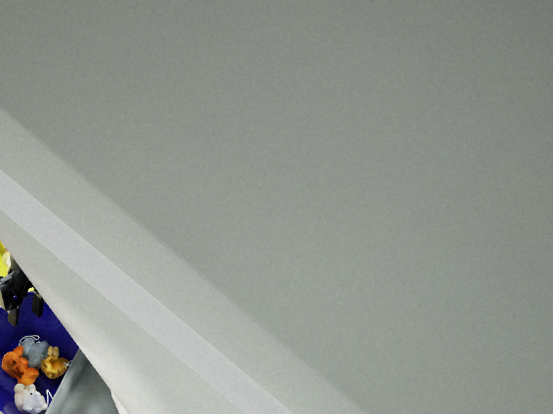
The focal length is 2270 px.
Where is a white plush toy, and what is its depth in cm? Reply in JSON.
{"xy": [26, 395], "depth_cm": 385.0}
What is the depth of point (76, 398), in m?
3.674
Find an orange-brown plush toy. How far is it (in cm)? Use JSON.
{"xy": [20, 366], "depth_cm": 388.1}
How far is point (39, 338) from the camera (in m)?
3.938
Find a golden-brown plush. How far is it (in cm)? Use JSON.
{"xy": [55, 370], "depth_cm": 388.6}
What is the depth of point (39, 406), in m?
3.843
